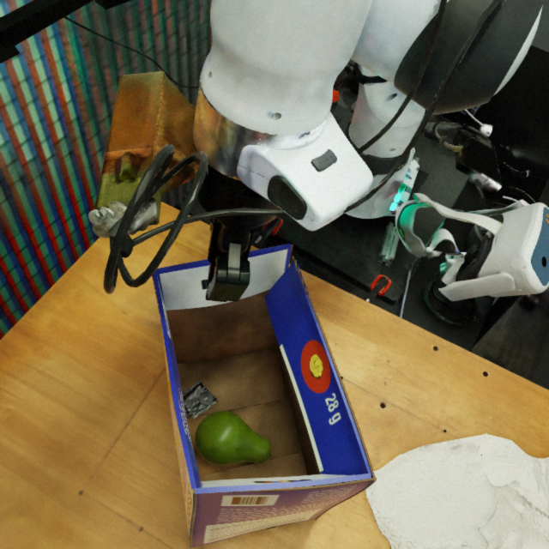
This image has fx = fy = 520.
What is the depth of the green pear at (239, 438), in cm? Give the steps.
True size ~ 9.0 cm
Endpoints: (194, 438), (265, 438)
Apparent size = 265 - 194 = 71 px
Distance = focal length * true size / apparent size = 520 * 9.0 / 71 = 65.9 cm
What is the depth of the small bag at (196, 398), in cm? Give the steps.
True size ~ 4.0 cm
Endpoints: (188, 388), (205, 410)
Apparent size = sqrt((205 - 188)**2 + (410 - 388)**2) = 28 px
Distance = focal length * true size / apparent size = 520 * 4.0 / 28 = 74.3 cm
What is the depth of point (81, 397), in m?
0.706
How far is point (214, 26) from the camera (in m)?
0.292
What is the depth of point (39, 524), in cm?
61.6
